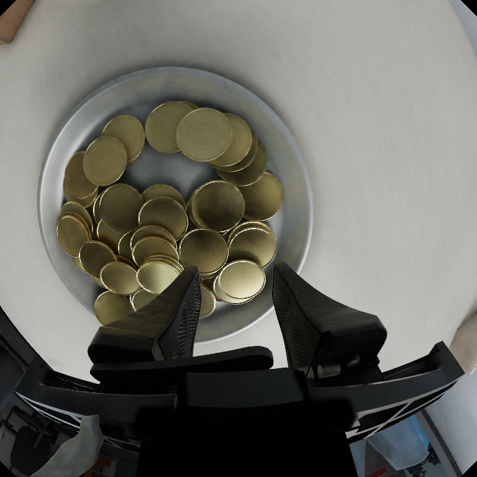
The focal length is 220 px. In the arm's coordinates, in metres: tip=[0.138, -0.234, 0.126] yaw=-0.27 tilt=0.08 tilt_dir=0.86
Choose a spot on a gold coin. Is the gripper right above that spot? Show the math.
Gold coin: pixel (213, 140)
Spot straight below the gripper: (233, 253)
Offset right in the picture: about -0.010 m
Offset up in the picture: about 0.074 m
Picture right, in the arm's axes = (cos(yaw), sin(yaw)) = (cos(-0.27), sin(-0.27)) = (0.964, -0.267)
Picture up, in the arm's axes = (-sin(yaw), cos(yaw)) = (0.267, 0.964)
Move = offset right * picture right + offset up * picture up = -0.010 * (0.964, -0.267) + 0.074 * (0.267, 0.964) = (0.010, 0.074) m
Goal = tip + move = (0.138, -0.234) + (0.010, 0.074) = (0.148, -0.160) m
Distance to move = sqrt(0.010^2 + 0.074^2) = 0.075 m
Lined up (within 0.02 m)? 0.075 >= 0.02, so no
